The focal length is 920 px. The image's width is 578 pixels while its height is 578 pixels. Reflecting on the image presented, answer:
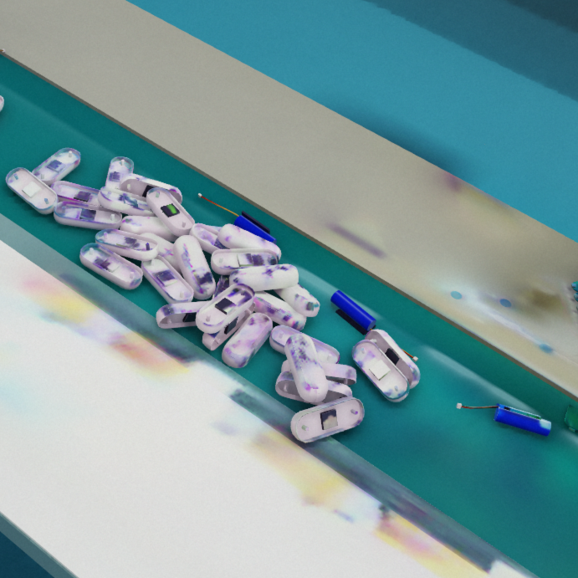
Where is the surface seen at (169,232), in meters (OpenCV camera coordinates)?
(-0.169, -0.080, 1.284)

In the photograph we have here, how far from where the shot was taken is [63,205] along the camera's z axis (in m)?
1.283

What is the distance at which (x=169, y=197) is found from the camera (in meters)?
1.312

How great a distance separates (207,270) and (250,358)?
0.142m

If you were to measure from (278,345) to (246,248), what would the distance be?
0.517 ft

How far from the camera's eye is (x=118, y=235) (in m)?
1.258

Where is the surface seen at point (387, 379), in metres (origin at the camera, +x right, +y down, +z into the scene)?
(0.123, 0.112, 1.169)

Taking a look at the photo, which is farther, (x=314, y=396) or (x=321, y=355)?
(x=321, y=355)

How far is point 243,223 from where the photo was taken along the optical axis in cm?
132.8

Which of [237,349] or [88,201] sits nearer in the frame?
[237,349]

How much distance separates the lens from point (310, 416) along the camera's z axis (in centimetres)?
108.0

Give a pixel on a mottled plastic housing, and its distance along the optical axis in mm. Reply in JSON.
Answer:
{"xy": [254, 338], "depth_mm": 1169}

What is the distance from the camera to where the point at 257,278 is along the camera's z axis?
1.212m

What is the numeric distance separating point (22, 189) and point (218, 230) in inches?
11.22

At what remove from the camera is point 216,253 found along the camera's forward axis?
1.244m

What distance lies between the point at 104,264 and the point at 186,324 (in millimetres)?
141

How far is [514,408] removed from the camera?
45.99 inches

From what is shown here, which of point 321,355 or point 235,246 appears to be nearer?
point 321,355
